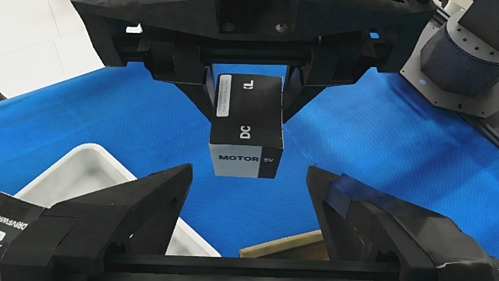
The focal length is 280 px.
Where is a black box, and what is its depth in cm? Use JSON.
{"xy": [248, 105], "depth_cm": 18.9}
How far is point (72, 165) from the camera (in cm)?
42.2
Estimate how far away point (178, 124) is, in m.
0.496
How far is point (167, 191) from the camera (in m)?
0.122
